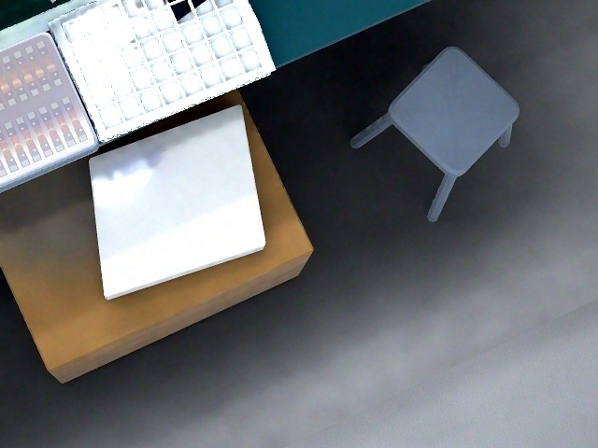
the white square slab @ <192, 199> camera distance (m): 4.42
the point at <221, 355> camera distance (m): 4.98
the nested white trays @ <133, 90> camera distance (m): 4.25
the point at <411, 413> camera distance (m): 4.99
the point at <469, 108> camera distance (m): 4.67
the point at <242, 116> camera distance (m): 4.47
